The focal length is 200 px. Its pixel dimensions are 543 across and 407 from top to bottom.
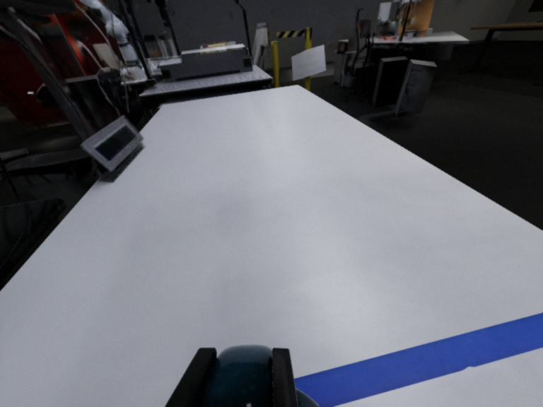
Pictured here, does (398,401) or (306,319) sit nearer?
(398,401)

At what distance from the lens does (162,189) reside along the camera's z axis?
44.9 cm

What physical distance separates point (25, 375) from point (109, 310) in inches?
3.14

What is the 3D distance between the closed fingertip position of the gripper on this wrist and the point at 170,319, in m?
0.197

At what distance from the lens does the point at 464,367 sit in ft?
0.590

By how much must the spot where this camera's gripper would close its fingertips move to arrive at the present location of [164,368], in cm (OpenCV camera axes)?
(-9.5, 9.4, 11.7)

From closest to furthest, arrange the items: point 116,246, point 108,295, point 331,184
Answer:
point 108,295, point 116,246, point 331,184

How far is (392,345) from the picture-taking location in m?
0.196

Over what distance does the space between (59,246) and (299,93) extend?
1.031 meters

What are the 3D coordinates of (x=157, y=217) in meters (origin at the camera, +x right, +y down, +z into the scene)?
(-0.213, 0.026, 0.378)

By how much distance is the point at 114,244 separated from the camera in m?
0.335

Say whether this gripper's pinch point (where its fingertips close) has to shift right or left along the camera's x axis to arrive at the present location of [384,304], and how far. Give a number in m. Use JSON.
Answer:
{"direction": "right", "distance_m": 0.137}

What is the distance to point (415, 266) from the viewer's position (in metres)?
0.257

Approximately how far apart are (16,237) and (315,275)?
1076 mm

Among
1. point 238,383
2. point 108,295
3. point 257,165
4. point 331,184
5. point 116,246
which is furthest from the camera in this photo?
point 257,165

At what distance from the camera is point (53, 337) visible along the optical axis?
23.2 cm

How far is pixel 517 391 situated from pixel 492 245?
169 millimetres

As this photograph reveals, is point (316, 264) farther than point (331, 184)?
No

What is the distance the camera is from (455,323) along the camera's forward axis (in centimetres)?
20.5

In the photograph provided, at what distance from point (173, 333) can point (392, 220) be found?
334mm

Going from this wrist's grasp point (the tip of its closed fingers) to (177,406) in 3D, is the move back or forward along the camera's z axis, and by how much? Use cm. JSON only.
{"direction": "back", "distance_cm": 2.7}

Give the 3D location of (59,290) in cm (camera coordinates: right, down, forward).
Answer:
(-29.3, 11.9, 27.9)

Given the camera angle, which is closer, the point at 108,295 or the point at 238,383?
the point at 238,383

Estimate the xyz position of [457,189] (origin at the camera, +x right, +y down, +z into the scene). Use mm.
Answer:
(330, -26, 360)

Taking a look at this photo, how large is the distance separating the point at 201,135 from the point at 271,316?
629mm

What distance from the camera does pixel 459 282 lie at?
9.28 inches

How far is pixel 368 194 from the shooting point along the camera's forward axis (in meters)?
0.371
